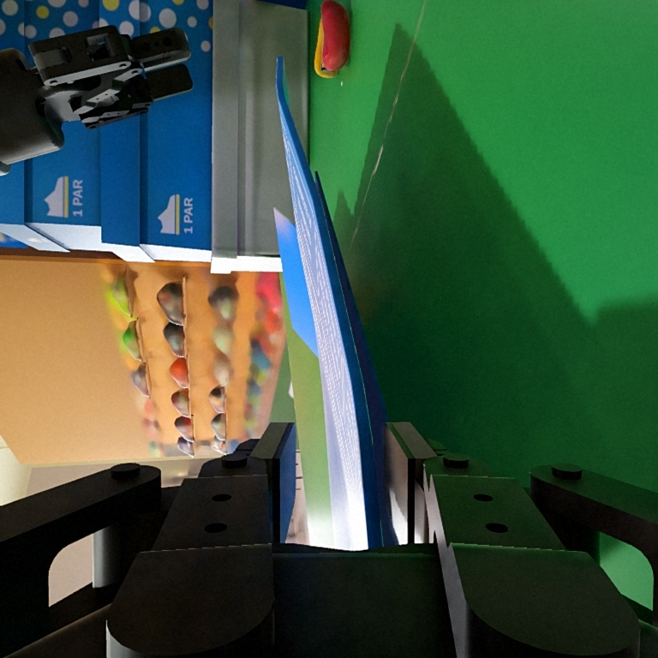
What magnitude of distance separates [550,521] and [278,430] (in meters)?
0.066

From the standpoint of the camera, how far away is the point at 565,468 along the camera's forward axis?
3.42 inches

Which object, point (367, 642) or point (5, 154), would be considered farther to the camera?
point (5, 154)

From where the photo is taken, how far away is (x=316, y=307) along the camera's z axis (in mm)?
271

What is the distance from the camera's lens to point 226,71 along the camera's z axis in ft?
1.845

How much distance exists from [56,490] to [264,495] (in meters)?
0.039

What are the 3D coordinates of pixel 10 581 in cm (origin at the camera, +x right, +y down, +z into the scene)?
(-4.1, 3.3, 6.4)

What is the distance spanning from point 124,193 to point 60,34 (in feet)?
0.609

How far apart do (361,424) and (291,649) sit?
0.318 ft

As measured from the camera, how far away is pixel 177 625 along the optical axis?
0.112 ft

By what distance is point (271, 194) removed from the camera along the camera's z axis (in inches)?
22.92

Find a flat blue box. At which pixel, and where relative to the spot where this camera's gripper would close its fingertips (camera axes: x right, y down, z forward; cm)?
(364, 502), offset (0.6, 0.8, -0.7)

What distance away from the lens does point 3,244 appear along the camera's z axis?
664 millimetres

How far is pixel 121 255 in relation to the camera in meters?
0.651

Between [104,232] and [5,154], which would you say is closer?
[5,154]

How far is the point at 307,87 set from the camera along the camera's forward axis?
588 mm

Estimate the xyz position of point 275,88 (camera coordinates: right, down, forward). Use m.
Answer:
(-0.063, -0.282, 0.579)

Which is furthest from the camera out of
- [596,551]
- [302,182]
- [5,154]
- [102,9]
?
[102,9]
